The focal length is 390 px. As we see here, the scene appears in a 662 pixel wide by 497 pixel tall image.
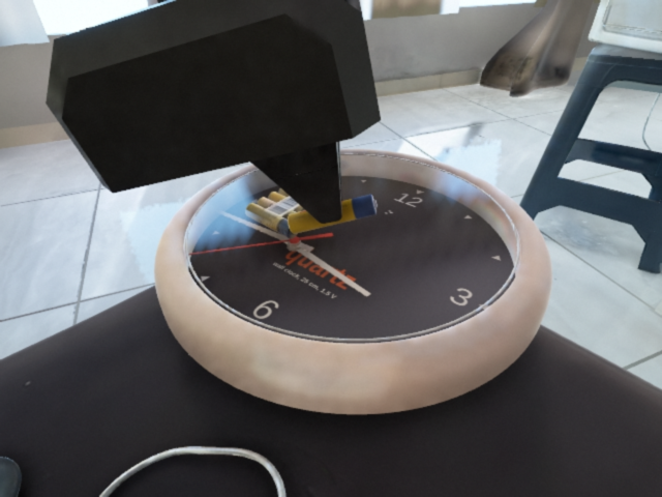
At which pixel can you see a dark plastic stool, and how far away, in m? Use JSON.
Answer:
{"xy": [620, 61], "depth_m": 0.848}

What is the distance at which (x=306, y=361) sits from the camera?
164 millimetres

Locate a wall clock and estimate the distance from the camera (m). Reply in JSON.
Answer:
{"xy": [369, 344], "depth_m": 0.169}

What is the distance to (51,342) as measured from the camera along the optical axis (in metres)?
0.235

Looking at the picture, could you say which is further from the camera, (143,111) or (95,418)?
(95,418)

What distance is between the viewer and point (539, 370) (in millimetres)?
208

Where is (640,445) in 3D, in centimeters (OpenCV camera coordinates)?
(13.9, 8.9, 17.5)

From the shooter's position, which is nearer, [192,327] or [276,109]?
[276,109]

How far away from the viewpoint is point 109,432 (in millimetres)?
184

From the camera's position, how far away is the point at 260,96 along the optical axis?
0.067 metres

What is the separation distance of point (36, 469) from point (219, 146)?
0.613 feet

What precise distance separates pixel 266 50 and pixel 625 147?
1.432m

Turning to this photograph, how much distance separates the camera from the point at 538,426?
183mm

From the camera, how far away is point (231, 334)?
0.176 metres

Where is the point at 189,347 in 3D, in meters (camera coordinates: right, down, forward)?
(-0.069, 0.048, 0.189)

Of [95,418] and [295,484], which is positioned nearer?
[295,484]

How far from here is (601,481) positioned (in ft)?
0.536

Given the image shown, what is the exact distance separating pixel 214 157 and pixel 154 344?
0.186 meters

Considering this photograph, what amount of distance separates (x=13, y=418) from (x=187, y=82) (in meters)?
0.212
